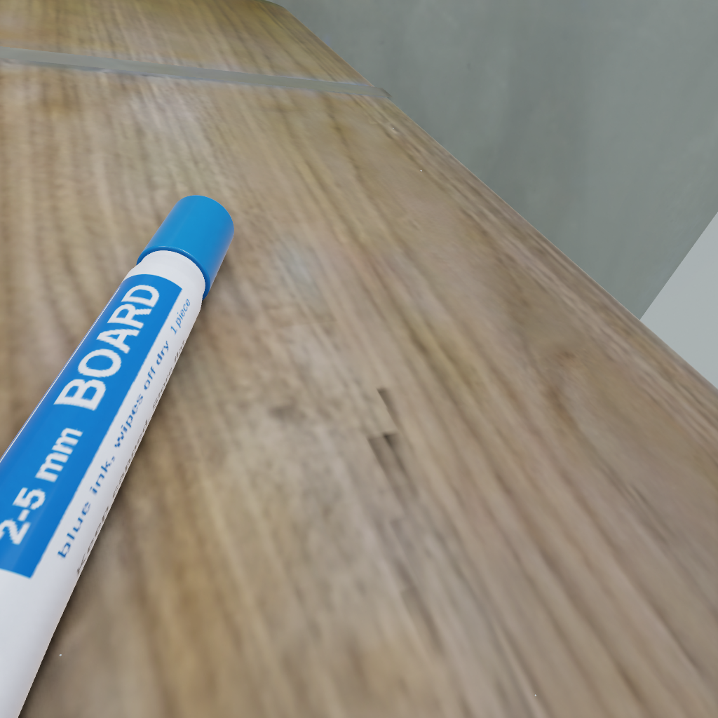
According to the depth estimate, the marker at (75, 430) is 7.7 cm from the camera.
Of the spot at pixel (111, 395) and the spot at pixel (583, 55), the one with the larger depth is the spot at pixel (583, 55).
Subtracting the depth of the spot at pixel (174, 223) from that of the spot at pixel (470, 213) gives 8.2 cm.
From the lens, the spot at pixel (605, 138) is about 70.4 cm away.
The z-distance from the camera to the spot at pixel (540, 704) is 7.9 cm.
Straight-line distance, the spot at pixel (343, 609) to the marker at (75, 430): 5.1 cm.
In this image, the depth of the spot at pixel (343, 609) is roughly 8.3 cm.
